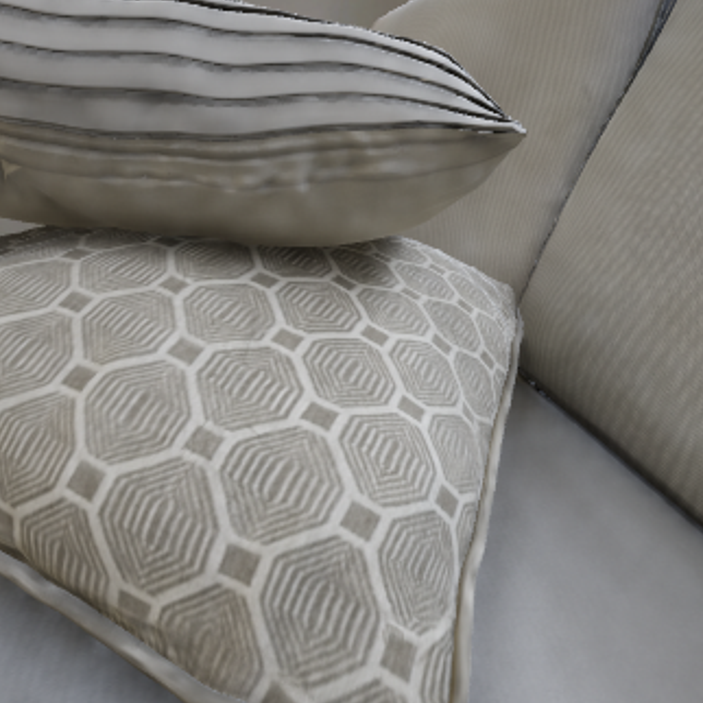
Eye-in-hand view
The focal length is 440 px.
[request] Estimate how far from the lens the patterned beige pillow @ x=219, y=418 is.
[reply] In camera coordinates, the patterned beige pillow @ x=219, y=418 has a depth of 7.1 in.
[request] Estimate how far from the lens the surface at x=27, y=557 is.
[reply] In camera coordinates, the surface at x=27, y=557 has a depth of 7.0 in.
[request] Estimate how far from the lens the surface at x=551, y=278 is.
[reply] In camera coordinates, the surface at x=551, y=278 has a depth of 17.2 in.
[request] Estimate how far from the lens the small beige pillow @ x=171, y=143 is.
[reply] In camera coordinates, the small beige pillow @ x=171, y=143 has a depth of 8.6 in.
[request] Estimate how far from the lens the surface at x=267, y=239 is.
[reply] In camera coordinates, the surface at x=267, y=239 has a depth of 10.2 in.
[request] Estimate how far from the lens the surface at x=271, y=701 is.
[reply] In camera coordinates, the surface at x=271, y=701 has a depth of 5.6 in.
